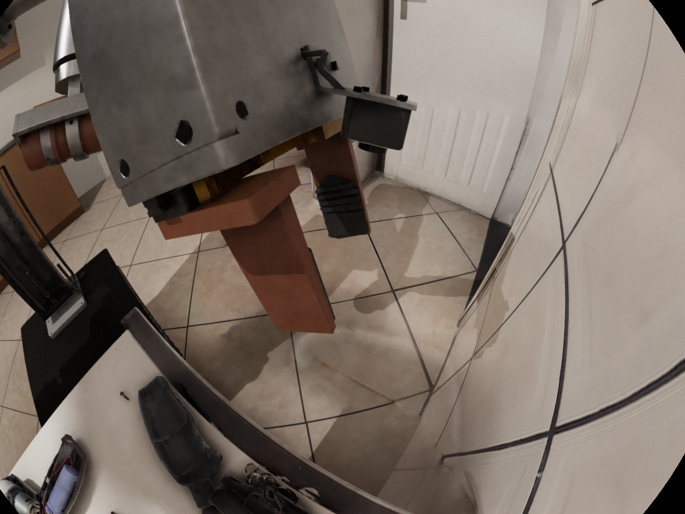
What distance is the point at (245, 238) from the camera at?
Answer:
about 89 millimetres
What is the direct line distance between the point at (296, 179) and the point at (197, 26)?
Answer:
about 50 millimetres
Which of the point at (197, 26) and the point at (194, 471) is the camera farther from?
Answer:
the point at (194, 471)
